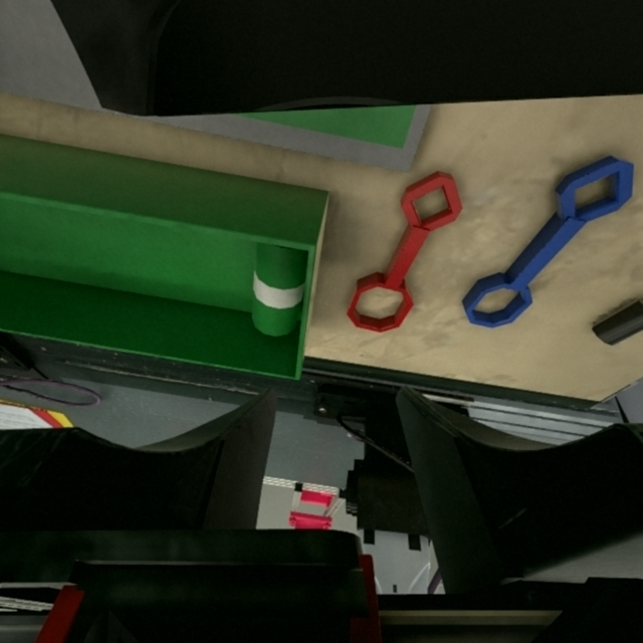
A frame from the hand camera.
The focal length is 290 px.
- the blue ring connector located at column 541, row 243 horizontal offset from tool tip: Right by 14.4cm.
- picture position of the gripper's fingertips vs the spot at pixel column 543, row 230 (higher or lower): Lower.
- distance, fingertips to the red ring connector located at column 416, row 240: 12.1cm.
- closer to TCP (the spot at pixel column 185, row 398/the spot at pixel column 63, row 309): The spot at pixel column 63, row 309.
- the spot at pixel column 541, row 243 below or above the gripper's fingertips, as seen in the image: Above.
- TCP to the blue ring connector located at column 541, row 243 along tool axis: 9.6cm.
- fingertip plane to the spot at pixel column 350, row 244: 12.2cm.
